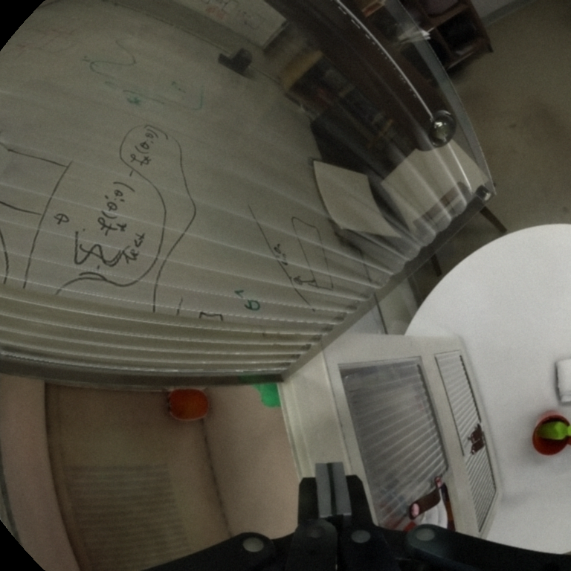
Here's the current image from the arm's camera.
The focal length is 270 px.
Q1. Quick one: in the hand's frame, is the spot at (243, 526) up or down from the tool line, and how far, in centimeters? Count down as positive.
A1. +25.4

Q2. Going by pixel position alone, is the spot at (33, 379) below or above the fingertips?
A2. above

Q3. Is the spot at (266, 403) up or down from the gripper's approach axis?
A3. down

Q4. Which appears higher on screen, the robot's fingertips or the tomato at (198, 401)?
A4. the tomato at (198, 401)

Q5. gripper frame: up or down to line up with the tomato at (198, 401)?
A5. down

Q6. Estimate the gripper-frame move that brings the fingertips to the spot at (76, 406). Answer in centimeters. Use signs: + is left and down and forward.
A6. +34.1, +7.7, +15.2

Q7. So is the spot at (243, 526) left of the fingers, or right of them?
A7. left

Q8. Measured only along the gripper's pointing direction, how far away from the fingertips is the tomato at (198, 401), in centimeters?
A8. 25.9

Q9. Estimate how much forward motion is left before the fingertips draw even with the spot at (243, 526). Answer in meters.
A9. 0.190

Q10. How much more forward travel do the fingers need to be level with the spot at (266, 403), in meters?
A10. 0.128

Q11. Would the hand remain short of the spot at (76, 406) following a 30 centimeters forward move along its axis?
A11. nope

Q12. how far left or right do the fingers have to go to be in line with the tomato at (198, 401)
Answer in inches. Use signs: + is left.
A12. +7.2

